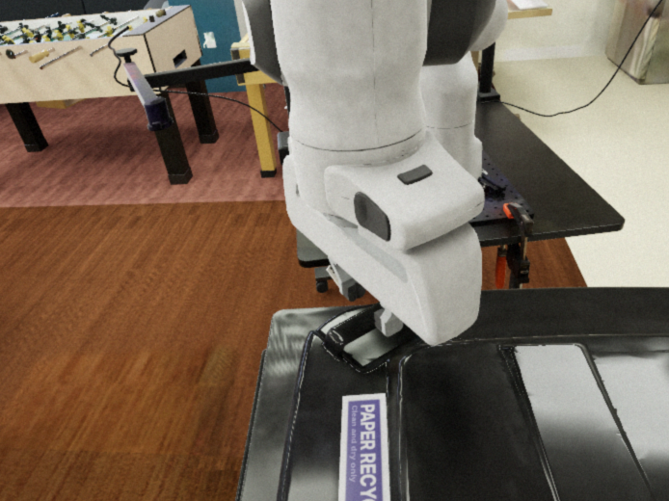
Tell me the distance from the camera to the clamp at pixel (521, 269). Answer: about 89.5 cm
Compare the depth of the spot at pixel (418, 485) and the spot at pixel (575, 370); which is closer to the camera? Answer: the spot at pixel (418, 485)
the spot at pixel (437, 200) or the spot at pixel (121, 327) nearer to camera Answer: the spot at pixel (437, 200)
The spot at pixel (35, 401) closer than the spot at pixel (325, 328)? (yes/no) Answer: no
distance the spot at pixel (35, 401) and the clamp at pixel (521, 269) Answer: about 168.0 cm
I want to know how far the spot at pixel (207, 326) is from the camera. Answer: about 196.3 cm
